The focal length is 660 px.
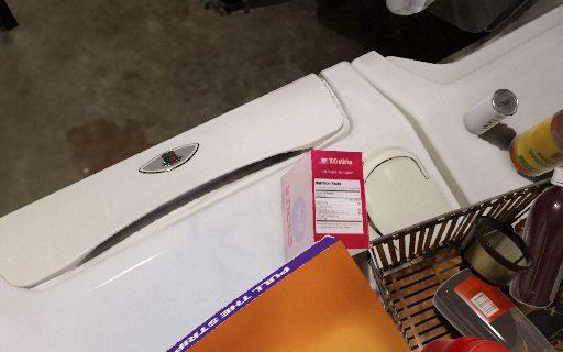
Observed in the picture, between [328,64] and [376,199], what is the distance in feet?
3.796

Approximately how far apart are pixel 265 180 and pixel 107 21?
1.182 meters

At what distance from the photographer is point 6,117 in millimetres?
1763

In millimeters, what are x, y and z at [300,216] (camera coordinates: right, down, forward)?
(24, 49, 809)

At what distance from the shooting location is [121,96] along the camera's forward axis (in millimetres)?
1848

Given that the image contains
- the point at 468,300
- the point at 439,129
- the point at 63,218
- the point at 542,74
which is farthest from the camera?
the point at 542,74

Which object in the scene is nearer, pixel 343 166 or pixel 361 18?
pixel 343 166

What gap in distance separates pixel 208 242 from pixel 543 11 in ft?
3.239

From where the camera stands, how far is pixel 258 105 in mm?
1015

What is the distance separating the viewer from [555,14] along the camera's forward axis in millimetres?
1152

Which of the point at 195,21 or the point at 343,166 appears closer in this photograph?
the point at 343,166

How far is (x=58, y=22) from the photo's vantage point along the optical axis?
1864mm

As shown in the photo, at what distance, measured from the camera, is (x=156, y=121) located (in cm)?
185.2

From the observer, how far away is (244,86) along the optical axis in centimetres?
193.9

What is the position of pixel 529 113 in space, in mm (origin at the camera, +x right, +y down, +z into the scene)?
(392, -98, 1041)

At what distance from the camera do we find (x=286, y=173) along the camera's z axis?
2.905 ft

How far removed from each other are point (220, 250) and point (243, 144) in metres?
0.173

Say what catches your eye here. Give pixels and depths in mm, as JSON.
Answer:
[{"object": "wicker wire basket", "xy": [511, 212], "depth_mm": 925}, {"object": "small can", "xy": [501, 100], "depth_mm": 935}]
